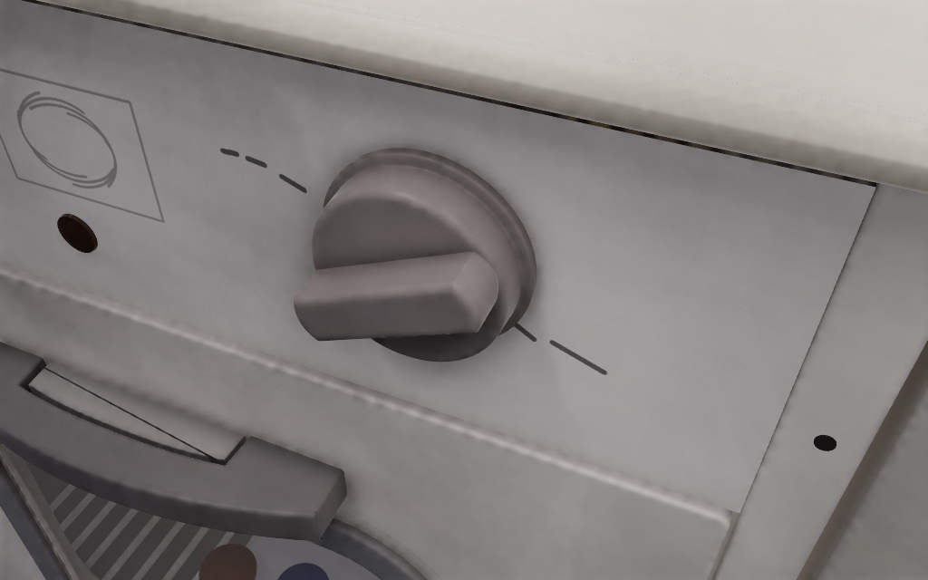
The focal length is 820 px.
<question>The oven knob — depth? Tell me briefly.</question>
<answer>14.8 centimetres or so.</answer>
<question>Width across the oven knob, please. Tell me briefly.</question>
<answer>Close to 4.2 centimetres.</answer>
